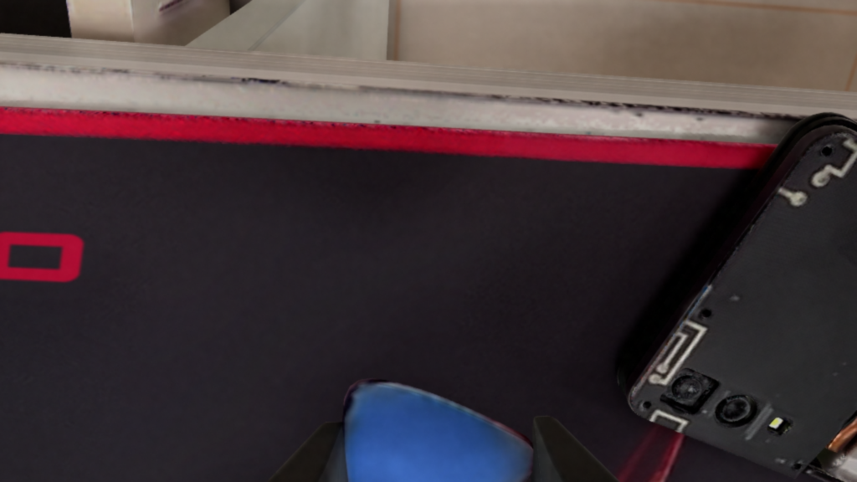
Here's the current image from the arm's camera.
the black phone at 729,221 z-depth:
148 millimeters
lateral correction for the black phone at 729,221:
right
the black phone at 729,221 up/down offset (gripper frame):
up: 17 millimeters
